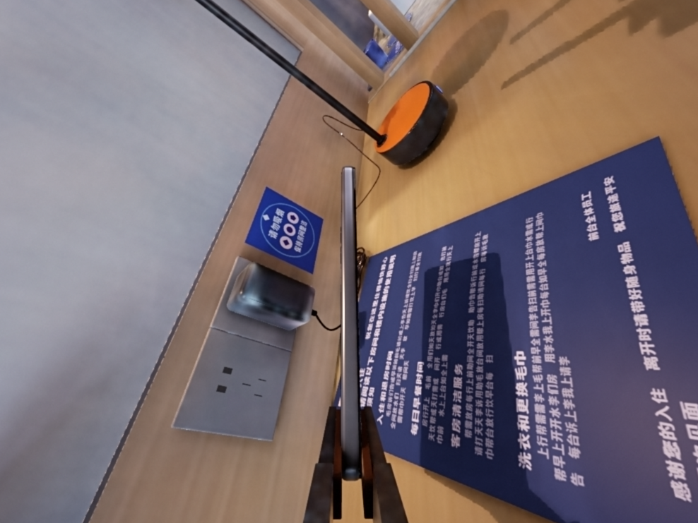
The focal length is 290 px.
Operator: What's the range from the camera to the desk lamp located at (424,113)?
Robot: 342 mm
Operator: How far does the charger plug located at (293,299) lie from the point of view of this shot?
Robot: 281 mm
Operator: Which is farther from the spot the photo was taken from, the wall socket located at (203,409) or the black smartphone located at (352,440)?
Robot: the wall socket
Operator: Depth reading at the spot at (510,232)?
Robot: 227 mm
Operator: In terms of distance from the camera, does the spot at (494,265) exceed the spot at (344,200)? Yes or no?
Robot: yes
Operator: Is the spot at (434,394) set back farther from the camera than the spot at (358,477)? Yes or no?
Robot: yes
